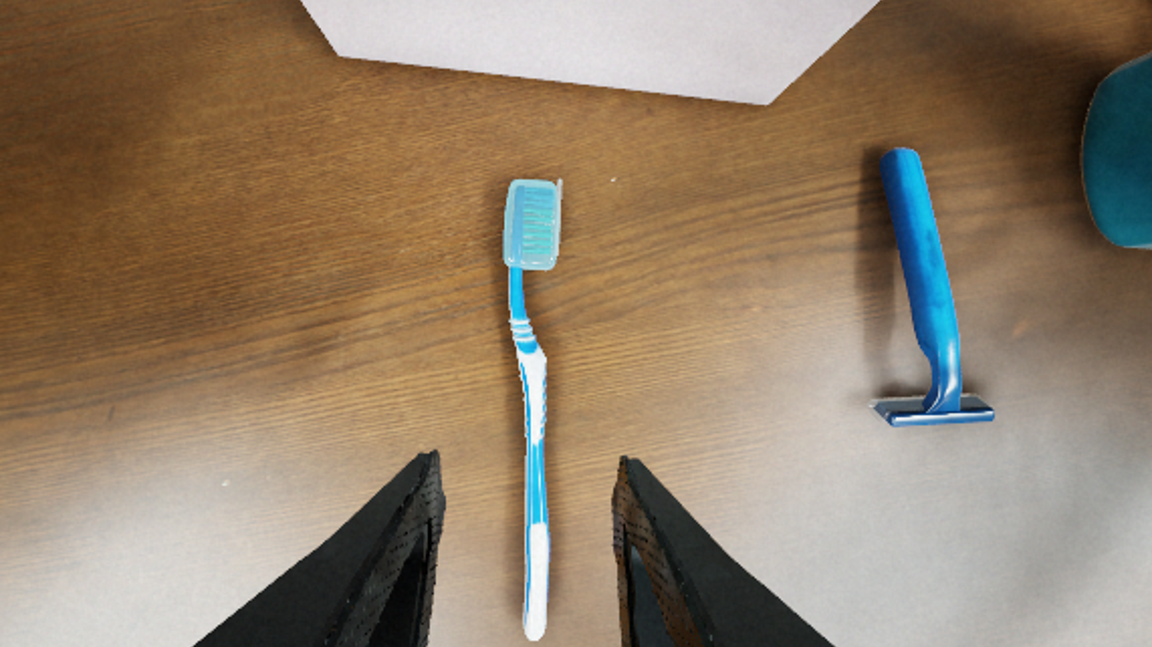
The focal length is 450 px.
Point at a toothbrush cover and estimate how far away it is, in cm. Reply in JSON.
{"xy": [533, 248], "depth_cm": 18.0}
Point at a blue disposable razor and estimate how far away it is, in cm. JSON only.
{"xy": [923, 309], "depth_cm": 17.6}
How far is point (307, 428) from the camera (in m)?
0.194
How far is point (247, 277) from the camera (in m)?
0.198
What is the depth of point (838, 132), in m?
0.195
